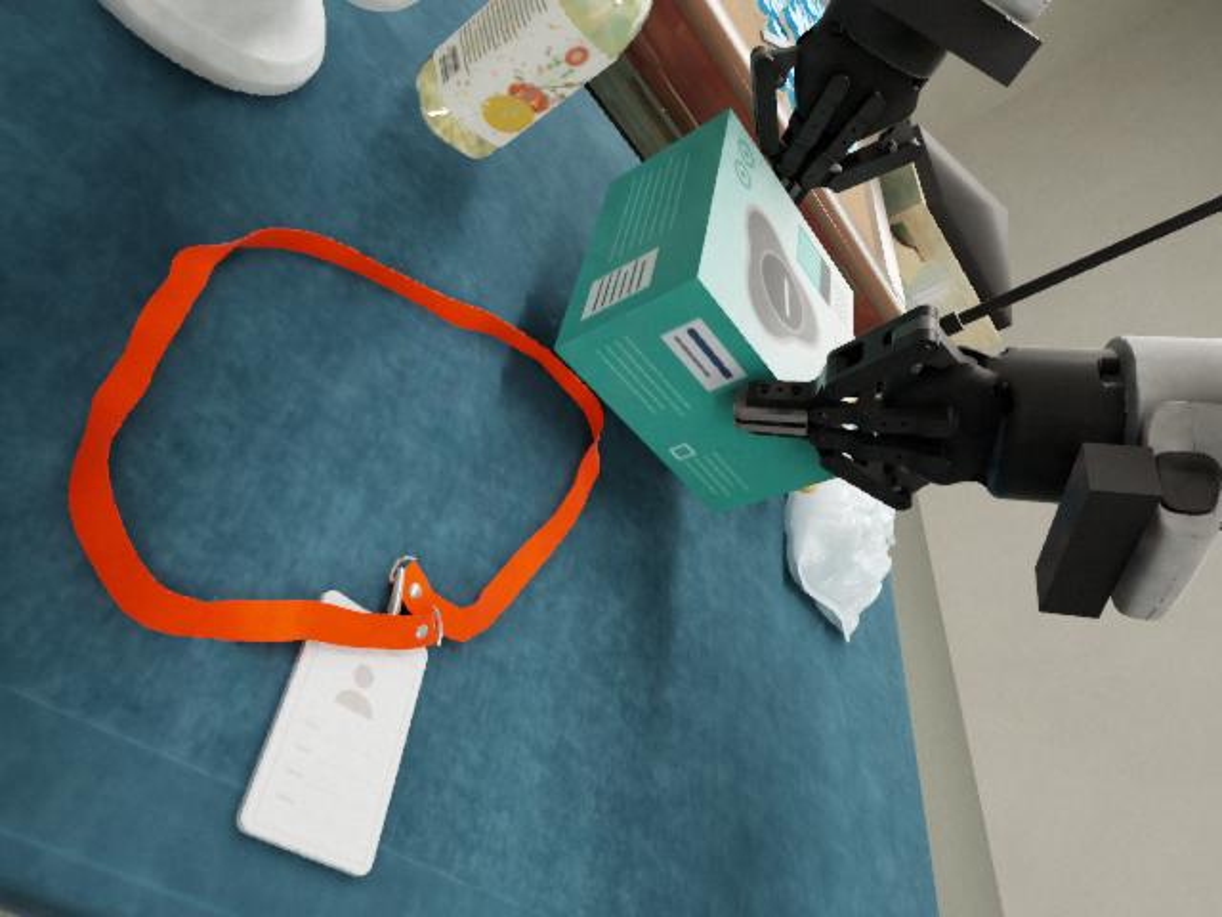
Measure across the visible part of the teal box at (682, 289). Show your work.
Actual span ≈ 23.2 cm
Opposite edges: (611, 181), (811, 485)
Span in the image = √((811 - 611)² + (485 - 181)²) = 364 px
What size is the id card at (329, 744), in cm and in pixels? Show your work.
Actual span ≈ 7.7 cm
Opposite edges: (300, 855), (356, 647)
Span in the image = √((356 - 300)² + (855 - 647)²) = 215 px
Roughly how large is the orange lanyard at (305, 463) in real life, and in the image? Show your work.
Actual span ≈ 21.6 cm
Opposite edges: (111, 372), (534, 572)
Span in the image = √((534 - 111)² + (572 - 372)²) = 468 px
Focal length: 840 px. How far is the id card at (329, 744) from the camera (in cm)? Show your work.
Depth = focal length × actual span / span in the image = 840 × 7.7 / 215 = 30.1 cm
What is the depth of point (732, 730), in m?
0.555
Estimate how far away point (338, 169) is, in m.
0.447
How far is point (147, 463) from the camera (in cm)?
30.2
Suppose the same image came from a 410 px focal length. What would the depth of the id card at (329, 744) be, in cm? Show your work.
Depth = focal length × actual span / span in the image = 410 × 7.7 / 215 = 14.7 cm
